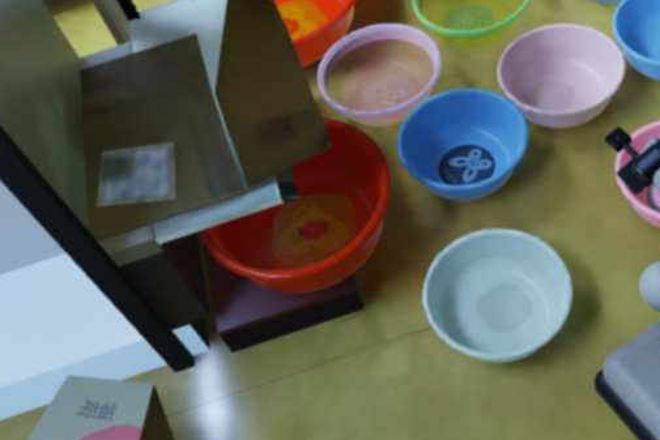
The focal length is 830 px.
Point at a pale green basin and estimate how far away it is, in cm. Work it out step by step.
Position in the image: (489, 307)
Endpoints: (428, 271), (567, 317)
Size in pixels = √((567 - 428)² + (317 - 271)²) = 146 px
Real size ≈ 34.3 cm
Distance from the camera = focal length × real size / size in pixels = 830 × 34.3 / 146 = 195.0 cm
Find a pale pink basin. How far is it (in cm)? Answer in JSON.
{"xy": [544, 58], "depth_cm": 246.8}
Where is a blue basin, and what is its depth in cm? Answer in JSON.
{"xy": [494, 133], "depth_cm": 235.5}
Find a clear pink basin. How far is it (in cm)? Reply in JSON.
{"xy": [370, 72], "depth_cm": 261.2}
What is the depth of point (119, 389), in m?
1.739
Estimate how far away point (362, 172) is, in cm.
217.6
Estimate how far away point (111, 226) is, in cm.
177.7
